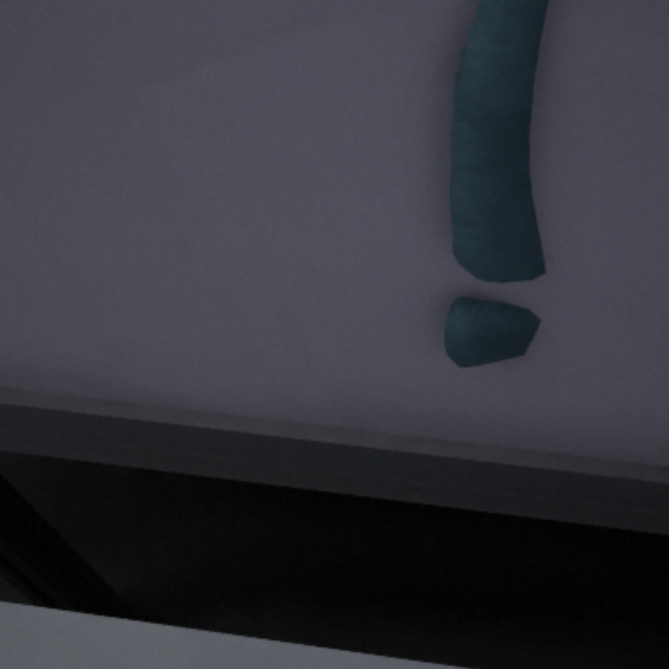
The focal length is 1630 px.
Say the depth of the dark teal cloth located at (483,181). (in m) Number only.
0.47
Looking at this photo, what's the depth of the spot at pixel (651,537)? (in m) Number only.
1.42
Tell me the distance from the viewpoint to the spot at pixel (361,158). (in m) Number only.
0.48
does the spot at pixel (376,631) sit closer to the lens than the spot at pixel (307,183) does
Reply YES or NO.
NO.
